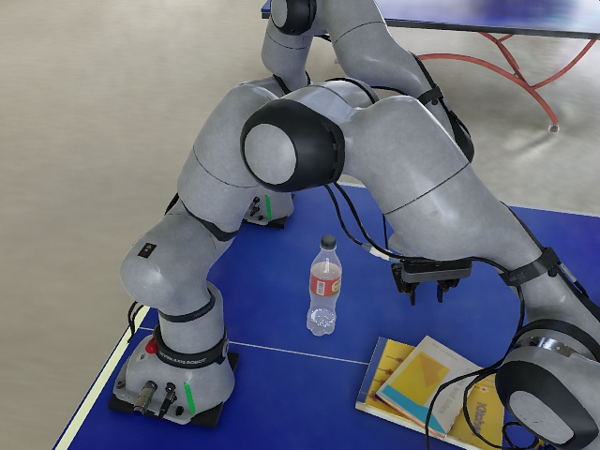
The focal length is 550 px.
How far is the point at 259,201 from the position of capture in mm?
1520

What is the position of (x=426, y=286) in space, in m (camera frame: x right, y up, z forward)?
(0.312, -0.152, 1.355)

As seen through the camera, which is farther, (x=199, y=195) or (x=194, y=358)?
(x=194, y=358)

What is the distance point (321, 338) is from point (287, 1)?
69.8 centimetres

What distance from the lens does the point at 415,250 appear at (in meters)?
0.61

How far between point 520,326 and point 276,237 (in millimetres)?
893

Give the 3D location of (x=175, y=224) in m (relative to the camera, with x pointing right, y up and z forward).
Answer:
(-0.187, 0.001, 0.826)

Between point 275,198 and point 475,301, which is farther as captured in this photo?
point 275,198

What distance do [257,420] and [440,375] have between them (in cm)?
36.6

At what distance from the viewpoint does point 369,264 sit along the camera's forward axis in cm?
141.7

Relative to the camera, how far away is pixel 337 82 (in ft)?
2.18

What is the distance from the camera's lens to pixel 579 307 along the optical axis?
653mm

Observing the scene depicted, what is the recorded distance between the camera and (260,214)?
5.070ft

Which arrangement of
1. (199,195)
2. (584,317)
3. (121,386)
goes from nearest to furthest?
(584,317) → (199,195) → (121,386)

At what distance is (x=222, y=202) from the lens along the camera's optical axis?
0.74 m

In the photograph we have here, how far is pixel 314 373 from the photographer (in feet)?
3.64

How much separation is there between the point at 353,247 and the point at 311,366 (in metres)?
0.44
